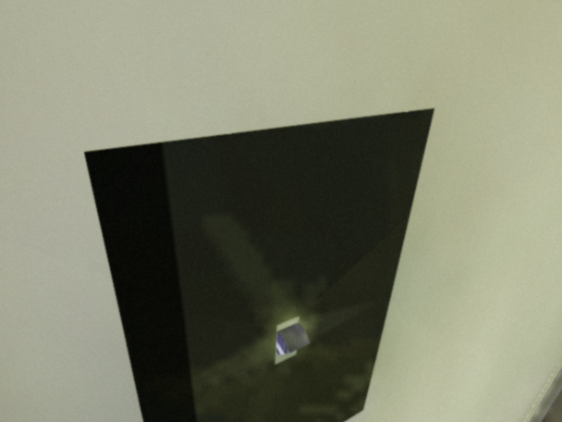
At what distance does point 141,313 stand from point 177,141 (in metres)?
0.036

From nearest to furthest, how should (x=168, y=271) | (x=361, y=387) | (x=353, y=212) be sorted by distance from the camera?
(x=168, y=271) → (x=353, y=212) → (x=361, y=387)

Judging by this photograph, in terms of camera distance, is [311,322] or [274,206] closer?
[274,206]

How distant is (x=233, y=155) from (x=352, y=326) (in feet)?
0.245

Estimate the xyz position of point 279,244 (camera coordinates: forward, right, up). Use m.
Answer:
(0.083, 0.000, -0.008)

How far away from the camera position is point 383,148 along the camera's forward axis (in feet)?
0.283

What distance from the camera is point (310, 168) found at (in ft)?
0.254

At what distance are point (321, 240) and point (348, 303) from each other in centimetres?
2.9

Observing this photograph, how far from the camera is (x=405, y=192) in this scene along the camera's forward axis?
98 mm

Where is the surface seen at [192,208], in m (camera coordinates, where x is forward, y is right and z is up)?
(0.067, -0.017, 0.000)

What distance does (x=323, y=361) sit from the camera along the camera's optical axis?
11.6 cm

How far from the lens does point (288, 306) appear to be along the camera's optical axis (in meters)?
0.094

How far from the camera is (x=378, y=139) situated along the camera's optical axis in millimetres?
84

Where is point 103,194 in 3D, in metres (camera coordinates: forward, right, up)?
(0.058, -0.029, 0.003)

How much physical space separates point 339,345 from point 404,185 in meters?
0.056

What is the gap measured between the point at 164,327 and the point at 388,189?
0.063 m

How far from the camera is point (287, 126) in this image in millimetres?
70

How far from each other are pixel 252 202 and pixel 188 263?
0.70 inches

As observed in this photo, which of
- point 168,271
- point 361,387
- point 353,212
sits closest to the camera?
point 168,271

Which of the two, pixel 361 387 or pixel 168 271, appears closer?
pixel 168 271

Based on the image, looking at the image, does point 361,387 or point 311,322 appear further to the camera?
point 361,387

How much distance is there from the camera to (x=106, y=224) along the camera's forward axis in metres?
0.060

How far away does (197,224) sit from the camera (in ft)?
0.227
